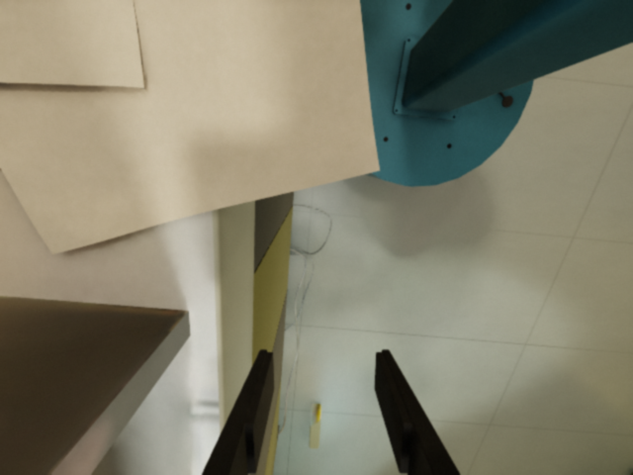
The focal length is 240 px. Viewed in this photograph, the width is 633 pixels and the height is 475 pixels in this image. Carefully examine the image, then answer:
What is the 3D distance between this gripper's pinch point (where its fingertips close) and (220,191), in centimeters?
11.3

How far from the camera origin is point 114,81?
115 millimetres

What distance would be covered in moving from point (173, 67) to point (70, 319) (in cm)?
15.5

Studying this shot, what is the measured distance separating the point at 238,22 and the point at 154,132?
0.067 metres

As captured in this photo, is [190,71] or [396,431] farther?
[190,71]

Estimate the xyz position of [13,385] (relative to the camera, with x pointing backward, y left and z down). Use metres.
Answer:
(-0.104, 0.131, 0.064)

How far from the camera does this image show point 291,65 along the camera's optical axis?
117 millimetres

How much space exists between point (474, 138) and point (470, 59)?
0.394m

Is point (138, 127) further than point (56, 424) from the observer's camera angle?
Yes

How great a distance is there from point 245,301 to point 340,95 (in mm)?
189

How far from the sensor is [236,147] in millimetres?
128

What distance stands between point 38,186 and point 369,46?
73.8 cm

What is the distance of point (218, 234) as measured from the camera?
0.147 meters

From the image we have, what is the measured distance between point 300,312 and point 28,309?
108.6cm

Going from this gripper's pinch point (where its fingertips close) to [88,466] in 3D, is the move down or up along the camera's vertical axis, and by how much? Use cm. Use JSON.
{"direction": "down", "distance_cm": 1.7}

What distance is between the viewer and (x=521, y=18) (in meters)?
0.269

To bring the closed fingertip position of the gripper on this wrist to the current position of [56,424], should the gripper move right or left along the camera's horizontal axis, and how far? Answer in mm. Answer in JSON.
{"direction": "left", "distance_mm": 103}

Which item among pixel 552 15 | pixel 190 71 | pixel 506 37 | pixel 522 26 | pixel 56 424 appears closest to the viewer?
pixel 56 424

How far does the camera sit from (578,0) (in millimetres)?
220

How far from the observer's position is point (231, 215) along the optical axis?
0.168 metres

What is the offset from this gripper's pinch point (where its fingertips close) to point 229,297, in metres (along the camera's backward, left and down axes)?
(-0.052, 0.069, -0.026)

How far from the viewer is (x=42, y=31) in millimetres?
111

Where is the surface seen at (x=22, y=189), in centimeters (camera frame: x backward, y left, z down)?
(-13.3, 16.3, -2.7)

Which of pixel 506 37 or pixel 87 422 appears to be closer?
pixel 87 422

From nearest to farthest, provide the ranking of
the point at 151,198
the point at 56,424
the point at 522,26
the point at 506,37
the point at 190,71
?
the point at 56,424 → the point at 190,71 → the point at 151,198 → the point at 522,26 → the point at 506,37

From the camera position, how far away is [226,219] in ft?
0.516

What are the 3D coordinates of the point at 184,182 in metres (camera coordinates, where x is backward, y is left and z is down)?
(-0.134, 0.073, -0.031)
